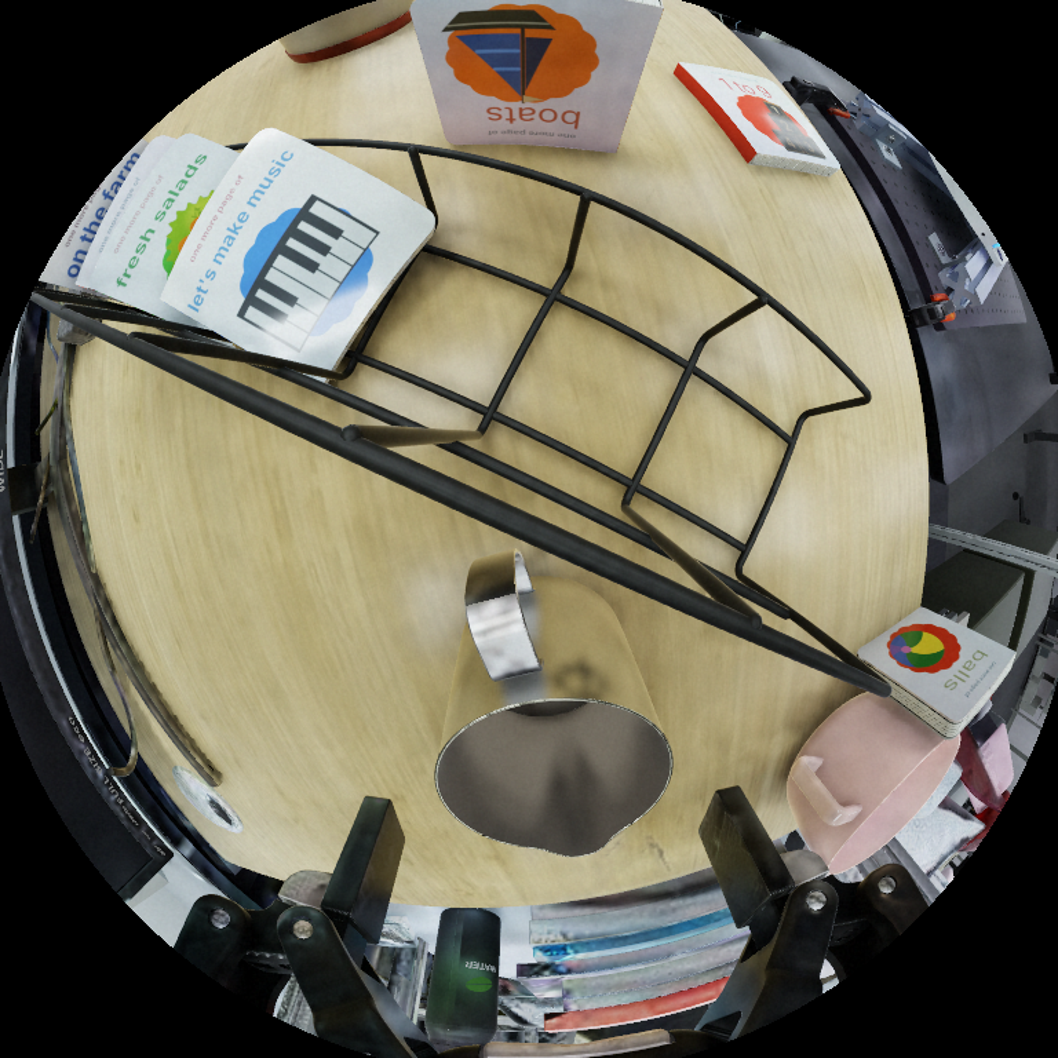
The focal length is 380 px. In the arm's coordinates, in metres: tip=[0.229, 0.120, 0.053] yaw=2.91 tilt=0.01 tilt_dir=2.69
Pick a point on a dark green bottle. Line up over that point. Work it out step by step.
Dark green bottle: pixel (475, 933)
Where the gripper would land: (542, 659)
Gap right in the picture ≈ -0.068 m
Gap up in the picture ≈ -0.418 m
Picture right, in the arm's axes = (cos(yaw), sin(yaw)) = (cos(2.91), sin(2.91)) = (-0.973, 0.230)
Picture up, in the arm's axes = (-sin(yaw), cos(yaw)) = (-0.230, -0.973)
Move = gap right × picture right + gap up × picture up = -0.068 × (-0.973, 0.230) + (-0.418) × (-0.230, -0.973) = (0.162, 0.391) m
Target = tip + move = (0.229, 0.120) + (0.162, 0.391) = (0.391, 0.511) m
Distance to move = √(0.162² + 0.391²) = 0.423 m
Lined up to begin with (within 0.02 m)? 0.423 ≥ 0.02, so no
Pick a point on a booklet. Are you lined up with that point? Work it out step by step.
Booklet: pixel (923, 663)
Where the gripper would land: (542, 659)
Gap right in the picture ≈ 0.238 m
Gap up in the picture ≈ -0.015 m
Picture right, in the arm's axes = (cos(yaw), sin(yaw)) = (cos(2.91), sin(2.91)) = (-0.973, 0.230)
Picture up, in the arm's axes = (-sin(yaw), cos(yaw)) = (-0.230, -0.973)
Move = gap right × picture right + gap up × picture up = 0.238 × (-0.973, 0.230) + (-0.015) × (-0.230, -0.973) = (-0.228, 0.069) m
Target = tip + move = (0.229, 0.120) + (-0.228, 0.069) = (0.001, 0.189) m
Distance to move = √((-0.228)² + 0.069²) = 0.238 m
Lined up (within 0.02 m)? 0.238 ≥ 0.02, so no
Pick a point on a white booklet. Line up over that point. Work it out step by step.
White booklet: pixel (745, 157)
Where the gripper would land: (542, 659)
Gap right in the picture ≈ 0.123 m
Gap up in the picture ≈ 0.286 m
Picture right, in the arm's axes = (cos(yaw), sin(yaw)) = (cos(2.91), sin(2.91)) = (-0.973, 0.230)
Picture up, in the arm's axes = (-sin(yaw), cos(yaw)) = (-0.230, -0.973)
Move = gap right × picture right + gap up × picture up = 0.123 × (-0.973, 0.230) + 0.286 × (-0.230, -0.973) = (-0.185, -0.250) m
Target = tip + move = (0.229, 0.120) + (-0.185, -0.250) = (0.044, -0.130) m
Distance to move = √((-0.185)² + (-0.250)²) = 0.311 m
Lined up to begin with (within 0.02 m)? 0.311 ≥ 0.02, so no
